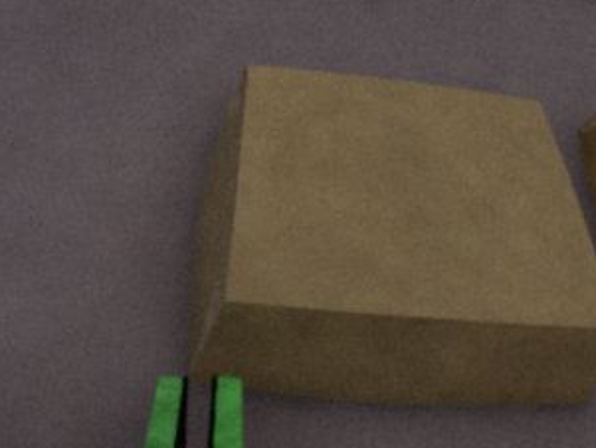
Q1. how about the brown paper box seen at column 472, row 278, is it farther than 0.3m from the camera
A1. no

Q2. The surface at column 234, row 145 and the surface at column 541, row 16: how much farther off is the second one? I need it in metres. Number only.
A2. 0.158

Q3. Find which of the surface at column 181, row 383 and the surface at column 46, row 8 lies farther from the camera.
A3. surface at column 46, row 8

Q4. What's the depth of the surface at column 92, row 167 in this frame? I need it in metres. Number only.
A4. 0.242

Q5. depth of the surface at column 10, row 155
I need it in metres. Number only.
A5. 0.241

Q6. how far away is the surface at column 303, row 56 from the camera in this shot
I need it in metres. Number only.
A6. 0.308

